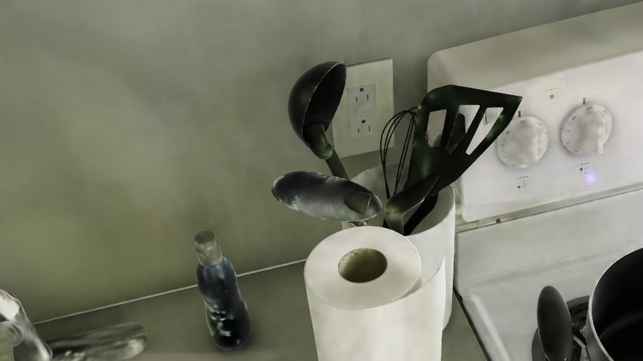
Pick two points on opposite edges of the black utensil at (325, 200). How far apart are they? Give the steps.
Physical size: about 4.1 cm
Opposite edges: (322, 218), (331, 175)
Apparent size = sqrt((331 - 322)^2 + (218 - 175)^2) = 44 px
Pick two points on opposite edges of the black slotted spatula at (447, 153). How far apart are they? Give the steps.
Physical size: about 6.7 cm
Opposite edges: (415, 124), (465, 170)
Apparent size = sqrt((465 - 415)^2 + (170 - 124)^2) = 68 px
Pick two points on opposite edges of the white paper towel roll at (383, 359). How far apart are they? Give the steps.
Physical size: about 11.0 cm
Opposite edges: (318, 359), (440, 359)
Apparent size = 440 - 318 = 122 px
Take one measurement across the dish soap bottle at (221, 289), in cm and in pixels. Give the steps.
Physical size: about 4.4 cm
Opposite edges: (202, 295), (238, 285)
Apparent size = sqrt((238 - 202)^2 + (295 - 285)^2) = 37 px
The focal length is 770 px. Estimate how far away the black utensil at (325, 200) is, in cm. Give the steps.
Distance = focal length * physical size / apparent size = 770 * 4.1 / 44 = 71.7 cm
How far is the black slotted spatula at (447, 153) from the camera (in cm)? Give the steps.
Distance = focal length * physical size / apparent size = 770 * 6.7 / 68 = 75.9 cm
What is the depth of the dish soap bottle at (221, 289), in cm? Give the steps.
Distance = focal length * physical size / apparent size = 770 * 4.4 / 37 = 91.6 cm
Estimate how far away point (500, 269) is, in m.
0.961
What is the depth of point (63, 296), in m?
0.954
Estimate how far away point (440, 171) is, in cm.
77.4
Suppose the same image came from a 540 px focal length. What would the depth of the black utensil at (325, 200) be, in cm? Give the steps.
Distance = focal length * physical size / apparent size = 540 * 4.1 / 44 = 50.3 cm
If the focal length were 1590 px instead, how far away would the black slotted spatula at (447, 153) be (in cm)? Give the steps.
Distance = focal length * physical size / apparent size = 1590 * 6.7 / 68 = 156.7 cm
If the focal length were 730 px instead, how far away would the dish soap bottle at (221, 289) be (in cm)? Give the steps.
Distance = focal length * physical size / apparent size = 730 * 4.4 / 37 = 86.8 cm
